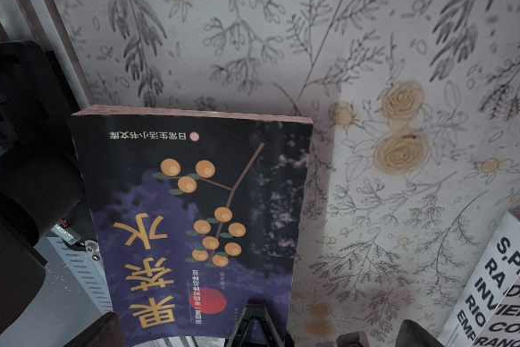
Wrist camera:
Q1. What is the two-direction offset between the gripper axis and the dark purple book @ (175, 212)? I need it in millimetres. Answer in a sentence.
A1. The alignment correction needed for the dark purple book @ (175, 212) in gripper coordinates is 58 mm to the left and 20 mm down.

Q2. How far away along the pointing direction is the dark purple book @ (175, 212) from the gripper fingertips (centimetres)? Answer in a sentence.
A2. The approach-axis offset between the TCP and the dark purple book @ (175, 212) is 10.3 cm.

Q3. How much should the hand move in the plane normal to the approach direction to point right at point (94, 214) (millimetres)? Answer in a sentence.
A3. The in-plane displacement from the gripper axis to point (94, 214) amounts to 110 mm to the left and 15 mm down.

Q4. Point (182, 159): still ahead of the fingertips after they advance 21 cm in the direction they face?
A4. No

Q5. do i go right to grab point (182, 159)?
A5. No

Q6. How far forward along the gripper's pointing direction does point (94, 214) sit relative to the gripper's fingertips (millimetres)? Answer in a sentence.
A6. Along where the gripper points, the separation between its tips and point (94, 214) is 92 mm.

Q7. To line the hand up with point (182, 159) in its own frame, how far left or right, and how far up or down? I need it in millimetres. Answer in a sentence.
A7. To line the gripper up with point (182, 159) in its own frame, it should move 49 mm to the left and 21 mm up.

